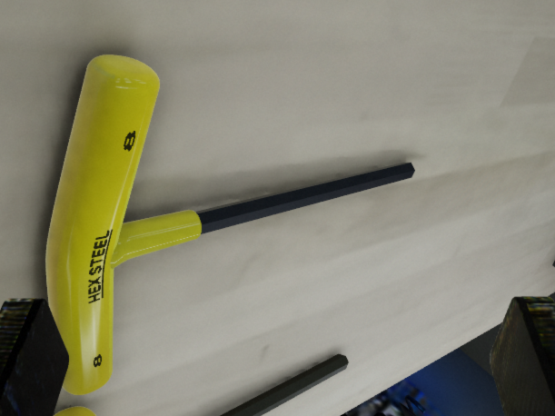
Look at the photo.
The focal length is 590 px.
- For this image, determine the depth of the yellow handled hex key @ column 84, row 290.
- roughly 18.8 cm
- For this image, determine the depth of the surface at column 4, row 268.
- roughly 18.7 cm
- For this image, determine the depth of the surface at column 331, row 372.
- roughly 38.3 cm
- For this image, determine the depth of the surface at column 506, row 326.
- roughly 11.1 cm
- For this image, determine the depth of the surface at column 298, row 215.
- roughly 27.4 cm
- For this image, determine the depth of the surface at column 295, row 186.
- roughly 26.0 cm
